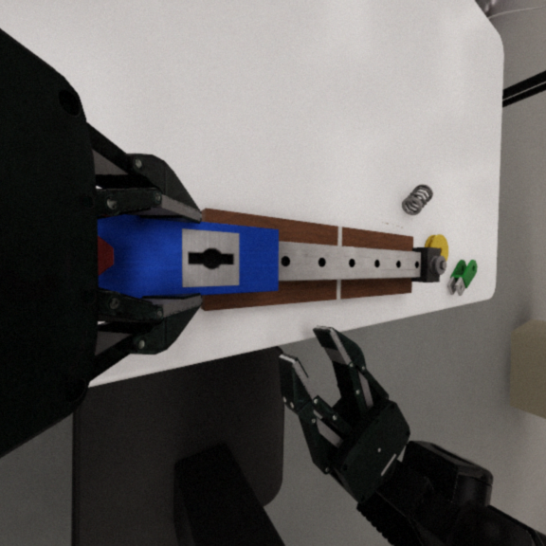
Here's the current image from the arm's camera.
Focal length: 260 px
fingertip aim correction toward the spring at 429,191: 244 millimetres to the right, then 106 millimetres up
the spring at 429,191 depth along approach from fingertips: 245 millimetres
